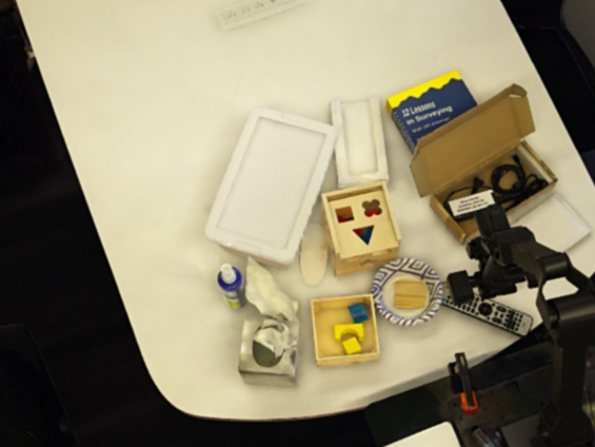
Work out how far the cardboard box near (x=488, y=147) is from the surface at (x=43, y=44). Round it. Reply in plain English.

The cardboard box near (x=488, y=147) and the surface at (x=43, y=44) sit about 1.1 m from each other.

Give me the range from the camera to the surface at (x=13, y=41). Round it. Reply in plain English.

The surface at (x=13, y=41) lies at roughly 2.4 m from the camera.

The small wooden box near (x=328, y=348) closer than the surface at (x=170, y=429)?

yes

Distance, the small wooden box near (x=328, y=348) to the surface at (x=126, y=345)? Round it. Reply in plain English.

Straight-line distance, the small wooden box near (x=328, y=348) to the surface at (x=126, y=345): 1.0 m.

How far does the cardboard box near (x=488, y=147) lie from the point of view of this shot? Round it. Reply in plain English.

Judging by eye, the cardboard box near (x=488, y=147) is 1.9 m from the camera.

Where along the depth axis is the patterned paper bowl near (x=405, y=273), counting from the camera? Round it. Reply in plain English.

From where the picture was taken, the patterned paper bowl near (x=405, y=273) is about 1.8 m away.

